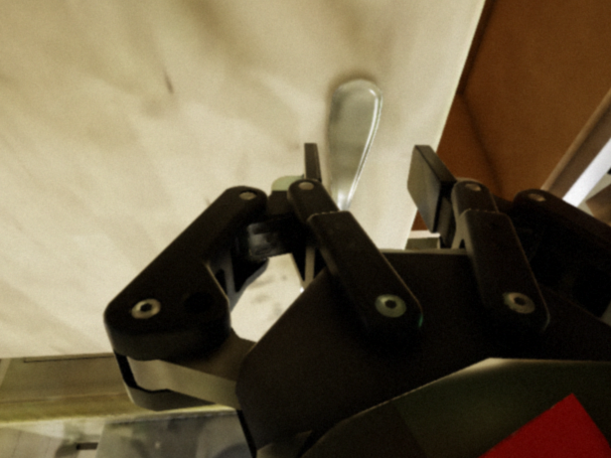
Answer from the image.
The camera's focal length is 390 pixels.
Measured from the camera, the closer of the point at (x=426, y=350) and the silver spoon located at (x=362, y=125) is the point at (x=426, y=350).
The point at (x=374, y=387) lies at roughly 7 centimeters from the camera.
Weighing the point at (x=314, y=151) against the point at (x=482, y=38) for camera distance, the nearer is the point at (x=314, y=151).
Along the camera's viewing axis, the point at (x=566, y=186) is 27 centimeters out.
The point at (x=591, y=59) has a depth from the camera of 23 centimeters.
The silver spoon located at (x=362, y=125) and the point at (x=591, y=59) are 18 centimeters apart.
A straight line from the point at (x=482, y=38) to the point at (x=182, y=428) would be 85 centimeters long.
